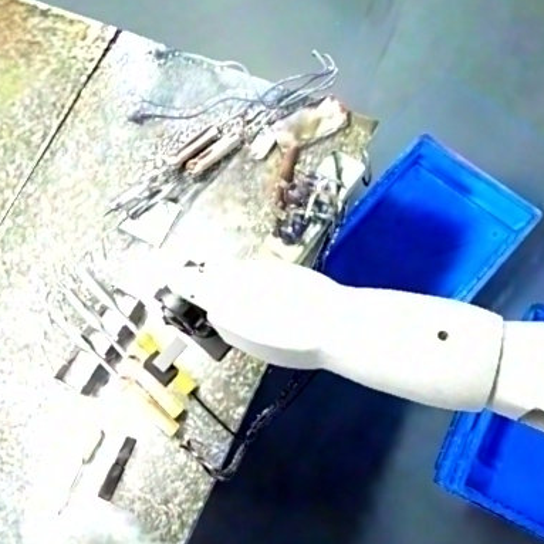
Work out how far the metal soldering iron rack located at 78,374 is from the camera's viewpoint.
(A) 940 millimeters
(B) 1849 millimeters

(A)

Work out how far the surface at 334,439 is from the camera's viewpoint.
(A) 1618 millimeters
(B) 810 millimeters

(A)

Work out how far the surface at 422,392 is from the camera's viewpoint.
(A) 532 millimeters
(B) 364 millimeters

(A)

